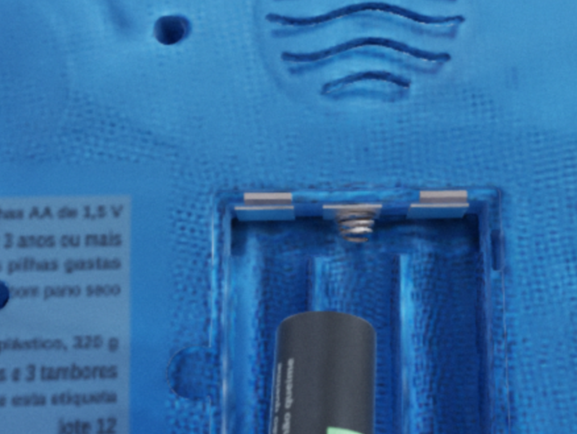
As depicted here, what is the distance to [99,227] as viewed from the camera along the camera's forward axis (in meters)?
0.193

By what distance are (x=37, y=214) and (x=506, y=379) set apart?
0.083m

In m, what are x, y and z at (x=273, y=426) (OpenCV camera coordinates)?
(-0.002, 0.028, 0.150)

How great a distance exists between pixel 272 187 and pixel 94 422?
0.159ft

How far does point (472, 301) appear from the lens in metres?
0.201

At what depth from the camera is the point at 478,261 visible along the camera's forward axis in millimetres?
201

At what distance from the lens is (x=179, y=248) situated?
0.192 metres

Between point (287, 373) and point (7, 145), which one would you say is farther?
point (7, 145)

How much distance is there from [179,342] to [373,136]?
4.8 cm

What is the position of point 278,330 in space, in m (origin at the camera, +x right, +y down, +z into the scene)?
(-0.001, 0.016, 0.157)

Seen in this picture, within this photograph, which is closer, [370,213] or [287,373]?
[287,373]

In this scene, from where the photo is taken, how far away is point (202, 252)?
19.2 cm

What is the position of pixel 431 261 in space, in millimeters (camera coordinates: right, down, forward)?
(26, 8, 205)

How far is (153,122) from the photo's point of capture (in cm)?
19.7

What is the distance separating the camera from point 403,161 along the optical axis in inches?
7.65

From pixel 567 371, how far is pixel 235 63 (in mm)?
77

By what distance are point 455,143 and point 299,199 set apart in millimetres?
28

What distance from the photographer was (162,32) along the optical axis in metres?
0.207

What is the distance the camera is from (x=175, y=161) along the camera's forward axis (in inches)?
7.70

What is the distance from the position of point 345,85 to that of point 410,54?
13 millimetres
